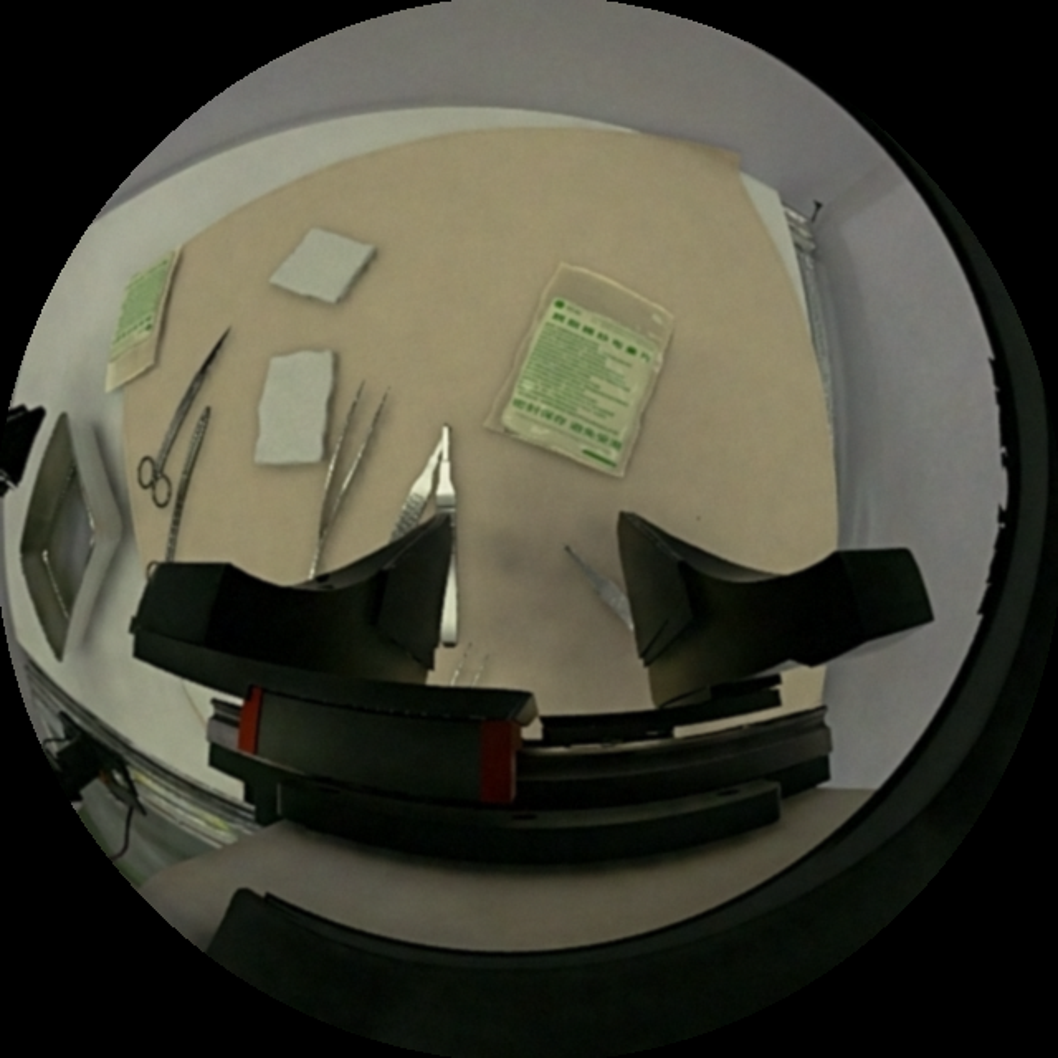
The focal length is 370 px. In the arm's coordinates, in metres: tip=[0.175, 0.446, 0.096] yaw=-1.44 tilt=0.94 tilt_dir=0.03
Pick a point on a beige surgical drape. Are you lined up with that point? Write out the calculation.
Beige surgical drape: at (764, 428)
Spot straight below the gripper: (518, 506)
Offset right in the image ≈ 0.186 m
Offset up in the image ≈ 0.056 m
Image right, in the arm's axes = (cos(yaw), sin(yaw)) = (cos(-1.44), sin(-1.44)) = (0.130, -0.991)
Image up, in the arm's axes = (-sin(yaw), cos(yaw)) = (0.991, 0.130)
Move = offset right × image right + offset up × image up = 0.186 × (0.130, -0.991) + 0.056 × (0.991, 0.130) = (0.080, -0.177) m
New position = tip + move = (0.175, 0.446) + (0.080, -0.177) = (0.255, 0.269) m
Distance to move = √(0.080² + (-0.177)²) = 0.194 m
Lined up (within 0.02 m)? 0.194 ≥ 0.02, so no
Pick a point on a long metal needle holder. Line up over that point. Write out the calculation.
Long metal needle holder: at (199, 440)
Spot straight below the gripper: (518, 506)
Offset right in the image ≈ -0.230 m
Offset up in the image ≈ 0.056 m
Image right, in the arm's axes = (cos(yaw), sin(yaw)) = (cos(-1.44), sin(-1.44)) = (0.130, -0.991)
Image up, in the arm's axes = (-sin(yaw), cos(yaw)) = (0.991, 0.130)
Move = offset right × image right + offset up × image up = -0.230 × (0.130, -0.991) + 0.056 × (0.991, 0.130) = (0.026, 0.235) m
New position = tip + move = (0.175, 0.446) + (0.026, 0.235) = (0.201, 0.681) m
Distance to move = √(0.026² + 0.235²) = 0.236 m
Lined up already (within 0.02 m)? 0.236 ≥ 0.02, so no
